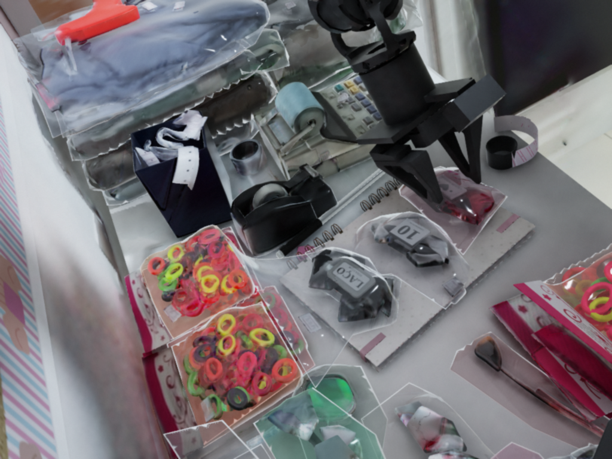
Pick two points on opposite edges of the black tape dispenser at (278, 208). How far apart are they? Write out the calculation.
Actual size ≈ 10.9 cm
Opposite edges: (237, 232), (325, 182)
Size in the image = √((325 − 237)² + (232 − 182)²) = 101 px
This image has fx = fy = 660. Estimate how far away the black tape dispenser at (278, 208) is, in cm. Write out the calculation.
Distance from the camera = focal length × actual size ÷ size in the image = 660 × 10.9 ÷ 101 = 71.2 cm
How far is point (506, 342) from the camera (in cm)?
55.6
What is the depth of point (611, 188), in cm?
186.1
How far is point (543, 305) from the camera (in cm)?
47.8
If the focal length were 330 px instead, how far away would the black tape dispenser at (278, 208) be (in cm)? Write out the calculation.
Distance from the camera = focal length × actual size ÷ size in the image = 330 × 10.9 ÷ 101 = 35.6 cm
